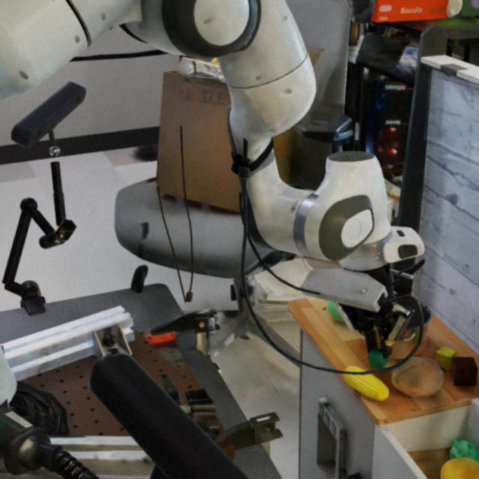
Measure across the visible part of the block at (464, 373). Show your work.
Real span: about 4.7 cm
Opposite edges: (464, 357), (464, 386)
Span in the image = 386 - 357 = 29 px
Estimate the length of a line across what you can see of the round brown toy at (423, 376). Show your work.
Real span: about 8.1 cm
Opposite edges: (391, 376), (443, 376)
Span in the image = 443 - 391 = 52 px
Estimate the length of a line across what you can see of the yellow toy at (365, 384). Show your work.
Real span: about 3.4 cm
Opposite edges: (360, 392), (372, 375)
Span in the image = sqrt((372 - 360)^2 + (392 - 375)^2) = 21 px
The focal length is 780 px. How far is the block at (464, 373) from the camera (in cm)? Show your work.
Depth = focal length * real span / span in the image = 780 * 4.7 / 29 = 126.4 cm
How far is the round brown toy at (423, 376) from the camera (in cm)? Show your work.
Depth = focal length * real span / span in the image = 780 * 8.1 / 52 = 121.5 cm
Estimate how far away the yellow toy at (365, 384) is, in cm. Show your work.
Depth = focal length * real span / span in the image = 780 * 3.4 / 21 = 126.3 cm
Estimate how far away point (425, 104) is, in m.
1.393
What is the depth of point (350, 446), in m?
1.336
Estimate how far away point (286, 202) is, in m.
1.131
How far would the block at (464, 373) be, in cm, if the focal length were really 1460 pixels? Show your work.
Depth = focal length * real span / span in the image = 1460 * 4.7 / 29 = 236.6 cm
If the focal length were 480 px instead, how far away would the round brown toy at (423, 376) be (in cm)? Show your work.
Depth = focal length * real span / span in the image = 480 * 8.1 / 52 = 74.8 cm
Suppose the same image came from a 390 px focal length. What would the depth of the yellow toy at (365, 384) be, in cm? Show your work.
Depth = focal length * real span / span in the image = 390 * 3.4 / 21 = 63.1 cm
